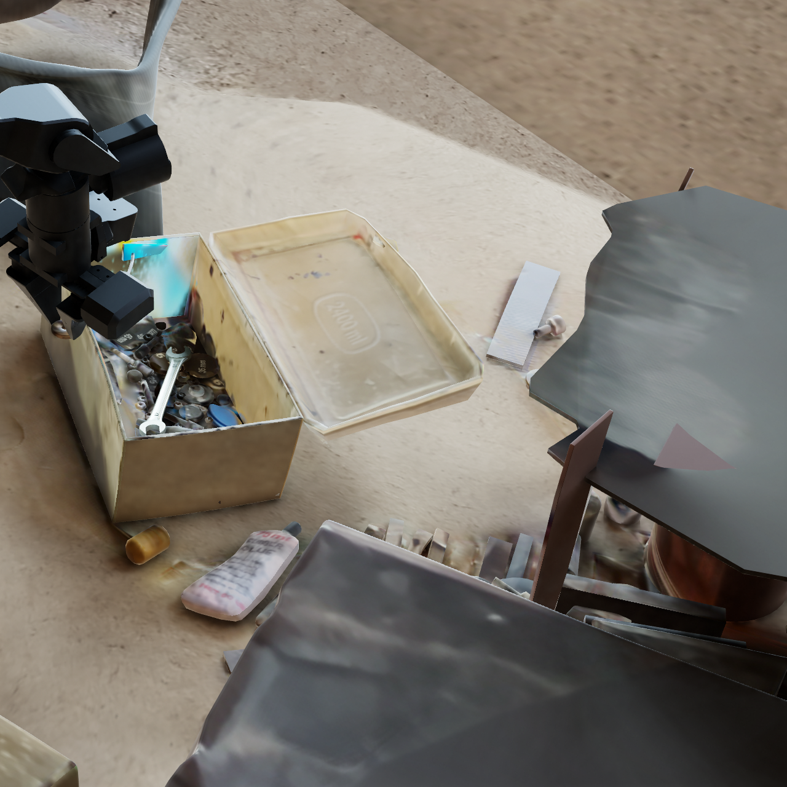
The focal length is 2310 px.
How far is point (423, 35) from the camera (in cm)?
311.4
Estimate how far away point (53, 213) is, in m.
2.049
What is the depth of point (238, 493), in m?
2.245
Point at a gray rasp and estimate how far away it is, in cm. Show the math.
Location: (516, 315)
Edges: (505, 307), (540, 321)
Apparent span = √((540 − 505)² + (321 − 307)²) = 38 px
Real span ≈ 4.3 cm
Distance = focal length × real span ÷ apparent span = 2310 × 4.3 ÷ 38 = 261.4 cm
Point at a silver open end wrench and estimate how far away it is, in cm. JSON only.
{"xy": [165, 388], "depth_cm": 234.2}
